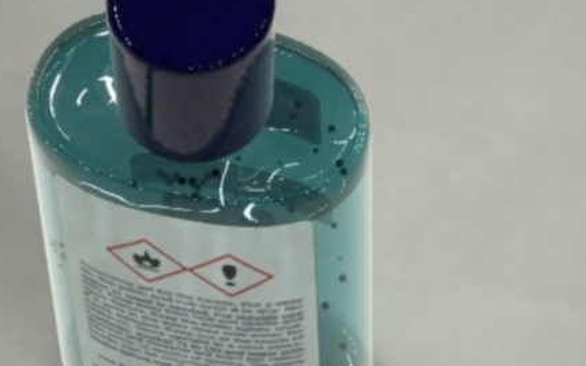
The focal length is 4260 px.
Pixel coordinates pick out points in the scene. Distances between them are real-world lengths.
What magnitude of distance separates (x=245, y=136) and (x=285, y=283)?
3.1cm

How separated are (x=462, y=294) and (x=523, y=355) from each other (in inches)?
0.57

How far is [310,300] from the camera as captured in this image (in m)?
0.622

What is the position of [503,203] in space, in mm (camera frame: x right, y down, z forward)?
(34, 3, 690)

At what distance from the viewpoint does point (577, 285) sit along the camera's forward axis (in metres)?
0.683

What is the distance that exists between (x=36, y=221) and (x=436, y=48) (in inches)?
2.86

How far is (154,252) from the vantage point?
0.611 m

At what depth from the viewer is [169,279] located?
0.618m

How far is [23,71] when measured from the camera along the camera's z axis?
0.704m

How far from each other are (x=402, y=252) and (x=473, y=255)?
11 mm

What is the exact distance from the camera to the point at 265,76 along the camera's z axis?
585 millimetres

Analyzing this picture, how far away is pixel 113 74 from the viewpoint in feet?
1.933

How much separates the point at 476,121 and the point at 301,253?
9.6 centimetres

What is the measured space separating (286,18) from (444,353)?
6.7 centimetres

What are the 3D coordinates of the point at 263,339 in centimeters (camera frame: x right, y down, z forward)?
(-0.4, 2.3, 63.0)

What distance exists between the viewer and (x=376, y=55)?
27.72 inches

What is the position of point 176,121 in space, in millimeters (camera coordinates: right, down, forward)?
(-16, -8, 584)

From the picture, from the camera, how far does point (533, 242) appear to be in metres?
0.687
